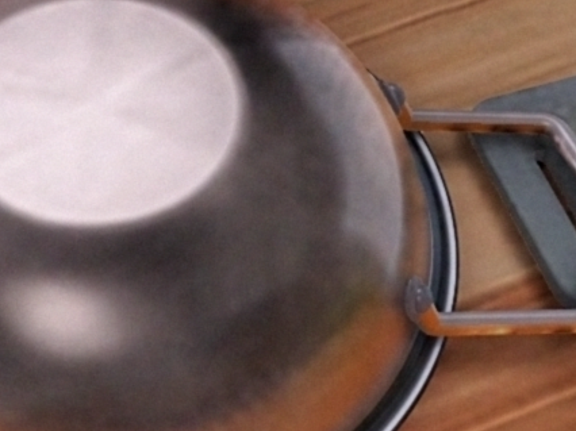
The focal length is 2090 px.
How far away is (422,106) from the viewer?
1.023 feet

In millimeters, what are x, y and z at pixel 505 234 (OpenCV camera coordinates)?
(31, 3, 299)

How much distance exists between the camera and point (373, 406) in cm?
27.4

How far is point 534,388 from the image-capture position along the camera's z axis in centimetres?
28.4

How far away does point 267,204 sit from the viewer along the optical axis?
261 mm

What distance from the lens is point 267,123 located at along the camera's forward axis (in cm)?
26.7

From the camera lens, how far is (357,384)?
269mm

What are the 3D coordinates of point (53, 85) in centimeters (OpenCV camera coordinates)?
(-3.0, -1.7, 26.8)

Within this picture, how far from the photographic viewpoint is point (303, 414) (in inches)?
10.37

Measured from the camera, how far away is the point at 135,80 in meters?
0.269

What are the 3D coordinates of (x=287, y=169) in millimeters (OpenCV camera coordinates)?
(0, -6, 264)

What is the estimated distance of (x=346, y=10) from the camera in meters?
0.322

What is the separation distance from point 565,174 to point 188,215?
68mm
